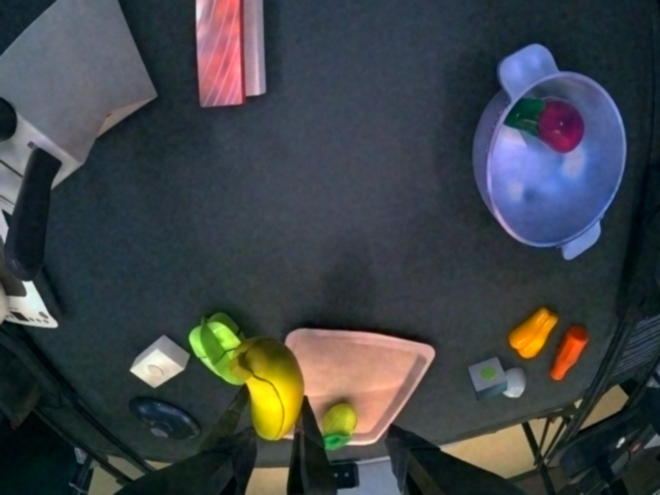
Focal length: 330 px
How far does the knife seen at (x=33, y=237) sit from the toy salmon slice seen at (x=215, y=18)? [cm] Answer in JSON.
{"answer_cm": 14.3}
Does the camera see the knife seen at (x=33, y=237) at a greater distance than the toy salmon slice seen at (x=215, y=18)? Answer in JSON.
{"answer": false}
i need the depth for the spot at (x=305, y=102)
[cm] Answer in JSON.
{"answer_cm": 20.5}
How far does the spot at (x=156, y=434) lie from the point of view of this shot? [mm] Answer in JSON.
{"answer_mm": 380}
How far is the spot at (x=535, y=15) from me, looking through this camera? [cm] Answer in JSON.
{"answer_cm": 16.6}
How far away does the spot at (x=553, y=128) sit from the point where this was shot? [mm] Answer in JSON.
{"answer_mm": 170}
